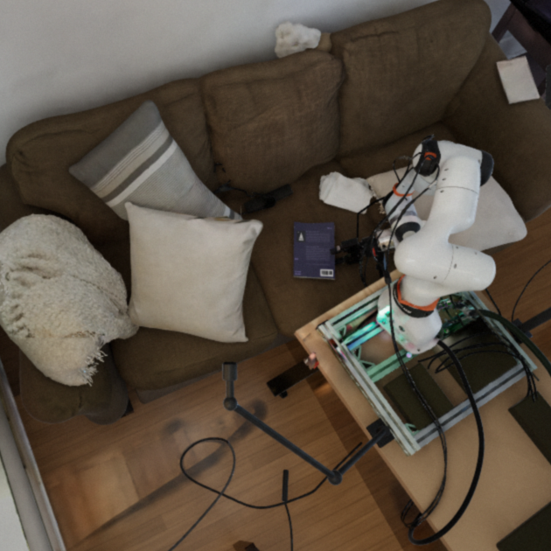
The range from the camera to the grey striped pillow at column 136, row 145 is 1.83 m.
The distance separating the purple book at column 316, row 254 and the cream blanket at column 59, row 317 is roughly 0.99 m.
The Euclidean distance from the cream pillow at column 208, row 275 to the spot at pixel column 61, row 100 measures 0.78 m.
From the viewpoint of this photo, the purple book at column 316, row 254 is 2.25 m away.
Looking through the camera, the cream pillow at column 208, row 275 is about 1.90 m away.
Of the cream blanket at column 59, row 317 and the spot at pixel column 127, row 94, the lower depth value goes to the cream blanket at column 59, row 317.
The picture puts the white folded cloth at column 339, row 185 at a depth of 2.39 m.
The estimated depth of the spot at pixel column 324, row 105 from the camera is 2.22 m.
